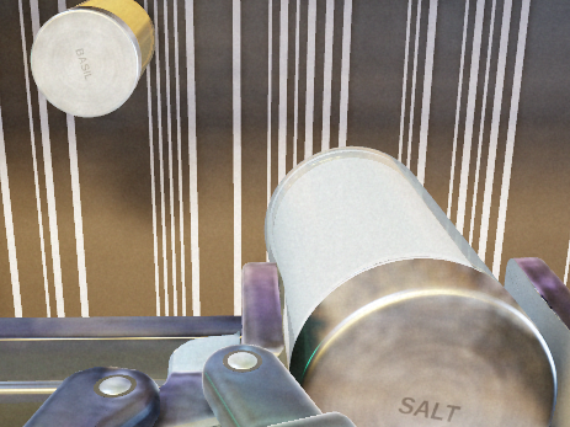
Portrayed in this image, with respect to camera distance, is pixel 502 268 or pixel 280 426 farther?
pixel 502 268

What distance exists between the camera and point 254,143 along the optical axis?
449mm

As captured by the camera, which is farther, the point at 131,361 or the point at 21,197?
the point at 21,197

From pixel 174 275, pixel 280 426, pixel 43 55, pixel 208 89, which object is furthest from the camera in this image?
pixel 174 275

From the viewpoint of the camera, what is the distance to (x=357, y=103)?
1.461ft

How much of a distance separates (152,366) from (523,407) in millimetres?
155

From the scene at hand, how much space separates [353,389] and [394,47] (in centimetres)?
32.4

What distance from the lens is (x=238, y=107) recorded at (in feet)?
1.450

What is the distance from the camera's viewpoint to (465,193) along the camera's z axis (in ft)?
1.527

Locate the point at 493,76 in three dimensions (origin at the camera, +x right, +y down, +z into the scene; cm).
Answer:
(10.9, -7.2, 44.5)

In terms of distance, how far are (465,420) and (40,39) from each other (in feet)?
0.842

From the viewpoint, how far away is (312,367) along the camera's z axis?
135mm

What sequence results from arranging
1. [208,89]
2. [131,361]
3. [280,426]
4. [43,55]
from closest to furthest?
[280,426], [131,361], [43,55], [208,89]

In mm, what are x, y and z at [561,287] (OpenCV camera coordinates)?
(50, 13, 152)

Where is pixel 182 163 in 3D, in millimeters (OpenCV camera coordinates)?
(-55, -27, 450)

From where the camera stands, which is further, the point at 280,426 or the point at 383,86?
the point at 383,86

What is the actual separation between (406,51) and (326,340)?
1.070 feet

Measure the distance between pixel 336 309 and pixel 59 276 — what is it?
1.169ft

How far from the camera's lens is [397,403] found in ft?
0.455

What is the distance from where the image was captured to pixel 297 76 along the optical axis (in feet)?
1.439

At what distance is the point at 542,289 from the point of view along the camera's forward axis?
151 mm

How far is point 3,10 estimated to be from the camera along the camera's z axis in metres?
0.418

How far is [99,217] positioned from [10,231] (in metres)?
0.050
